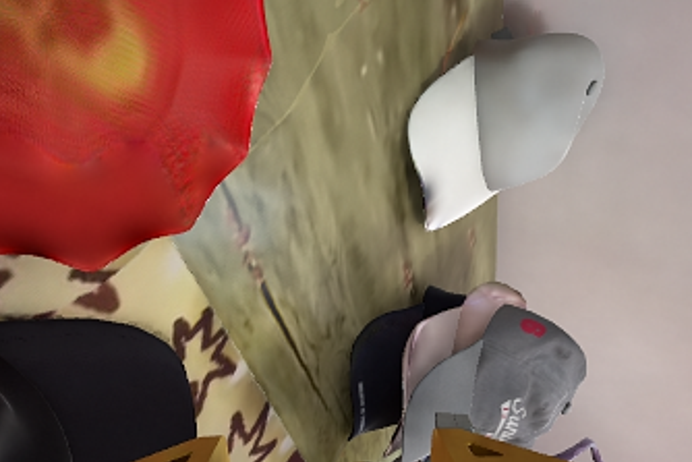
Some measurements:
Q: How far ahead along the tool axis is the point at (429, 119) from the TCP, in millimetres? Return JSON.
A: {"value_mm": 405}
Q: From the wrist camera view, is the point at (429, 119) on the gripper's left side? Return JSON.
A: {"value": false}
